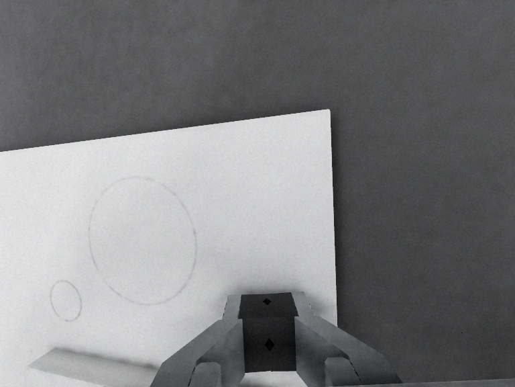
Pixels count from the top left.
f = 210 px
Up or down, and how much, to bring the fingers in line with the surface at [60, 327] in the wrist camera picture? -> Jog 3.1 cm down.
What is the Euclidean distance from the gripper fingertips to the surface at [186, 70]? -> 10.9 cm.
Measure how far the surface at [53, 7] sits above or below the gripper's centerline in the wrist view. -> Looks like 14.4 cm up.
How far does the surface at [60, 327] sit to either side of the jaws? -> It comes to 11.4 cm left.
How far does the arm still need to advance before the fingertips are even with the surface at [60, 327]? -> Roughly 3.2 cm.
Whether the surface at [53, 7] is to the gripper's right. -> no
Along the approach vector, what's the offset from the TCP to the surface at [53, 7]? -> Something like 3.7 cm.
